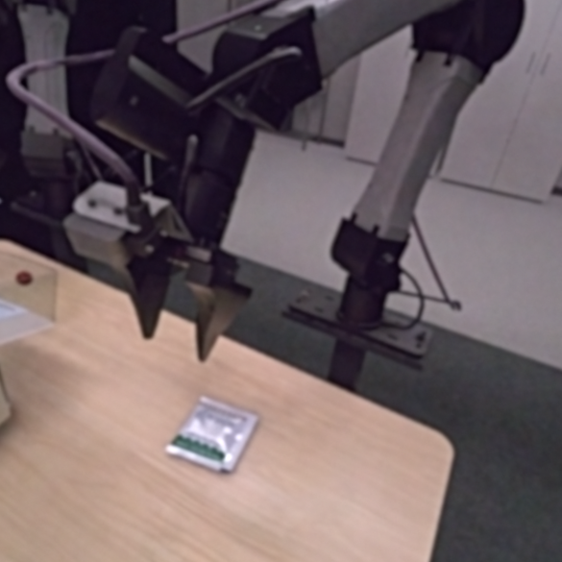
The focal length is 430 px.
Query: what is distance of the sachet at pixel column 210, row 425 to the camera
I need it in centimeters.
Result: Somewhere near 43.5cm.
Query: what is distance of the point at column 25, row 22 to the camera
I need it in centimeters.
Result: Somewhere near 70.6cm.
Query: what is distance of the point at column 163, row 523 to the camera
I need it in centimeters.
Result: Somewhere near 35.1cm.
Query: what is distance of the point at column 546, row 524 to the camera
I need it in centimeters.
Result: Somewhere near 111.0cm.
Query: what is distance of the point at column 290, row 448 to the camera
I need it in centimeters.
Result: Somewhere near 43.3cm.
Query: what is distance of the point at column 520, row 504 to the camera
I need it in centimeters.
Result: Somewhere near 115.2cm.
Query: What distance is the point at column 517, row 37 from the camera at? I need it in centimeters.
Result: Roughly 45.1cm from the viewpoint.
